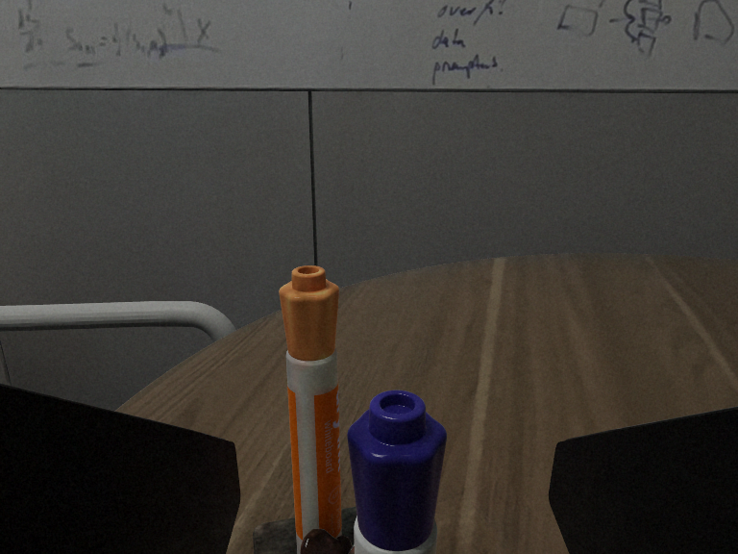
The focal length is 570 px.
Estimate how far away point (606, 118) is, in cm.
93.0
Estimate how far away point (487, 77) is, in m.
0.971
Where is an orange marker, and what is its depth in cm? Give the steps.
Location: (314, 423)
Endpoints: (291, 452), (339, 450)
Span in the image = √((339 - 291)² + (452 - 450)²) = 48 px
Actual span ≈ 1.7 cm
Depth = focal length · actual span / span in the image = 570 · 1.7 / 48 = 20.2 cm
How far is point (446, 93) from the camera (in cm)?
100.3
